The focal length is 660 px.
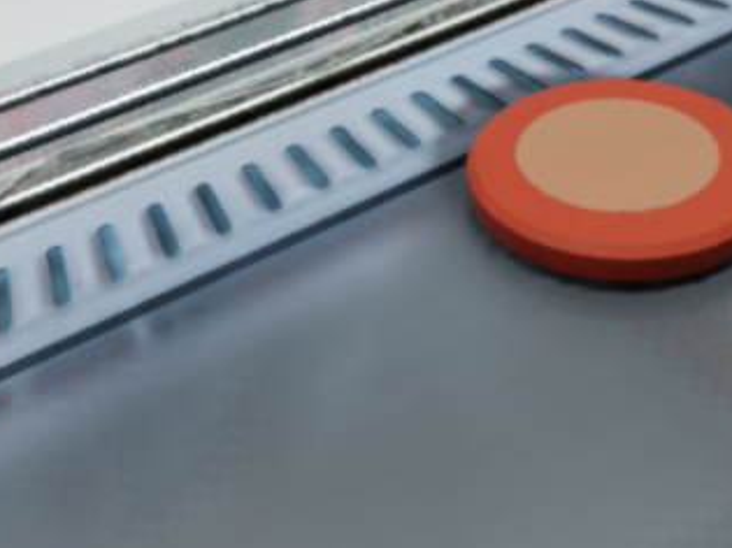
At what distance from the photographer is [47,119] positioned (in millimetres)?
181

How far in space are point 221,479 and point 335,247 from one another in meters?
0.048

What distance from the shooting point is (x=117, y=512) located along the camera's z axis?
0.313 feet

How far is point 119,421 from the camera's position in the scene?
10.6 centimetres

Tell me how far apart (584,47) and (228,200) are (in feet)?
0.303

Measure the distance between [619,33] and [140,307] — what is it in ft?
0.418

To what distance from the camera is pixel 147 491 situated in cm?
9.7

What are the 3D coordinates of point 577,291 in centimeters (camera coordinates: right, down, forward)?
(3.4, 0.2, 10.9)

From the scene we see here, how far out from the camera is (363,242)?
12.5 cm

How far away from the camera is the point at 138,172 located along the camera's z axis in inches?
5.90

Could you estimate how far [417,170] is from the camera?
0.133 m

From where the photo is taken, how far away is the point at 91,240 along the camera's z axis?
135mm

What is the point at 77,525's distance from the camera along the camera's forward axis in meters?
0.095

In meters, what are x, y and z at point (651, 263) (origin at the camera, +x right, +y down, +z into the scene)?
(0.043, -0.002, 0.102)

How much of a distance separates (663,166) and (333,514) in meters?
0.078

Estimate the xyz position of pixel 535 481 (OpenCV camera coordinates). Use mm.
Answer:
(22, 26, 89)

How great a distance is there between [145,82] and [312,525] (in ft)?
0.472
